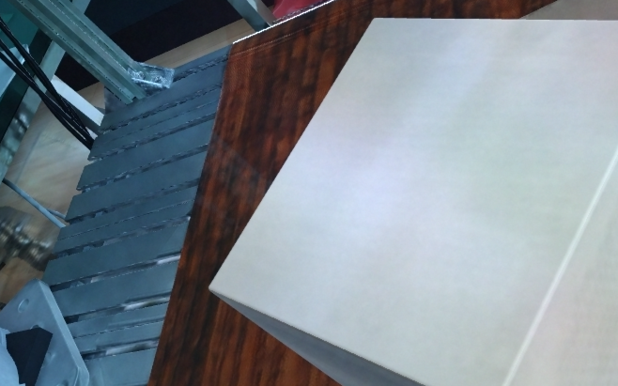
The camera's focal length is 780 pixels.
closer to viewer the point at column 601, row 14 vs the point at column 485, row 270 = the point at column 485, row 270
the point at column 548, row 357 z distance from camera = 98 millimeters
the point at column 423, row 72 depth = 132 millimeters
the point at column 602, row 352 depth value = 108 millimeters
true distance the point at column 485, row 270 to the point at column 548, row 357 = 14 millimeters
line length the point at column 602, row 352 to the point at column 423, row 72 = 53 millimeters
measured distance the point at column 301, row 204 to the point at column 36, row 291 = 666 millimeters
range to the point at column 301, row 204 = 132 millimeters
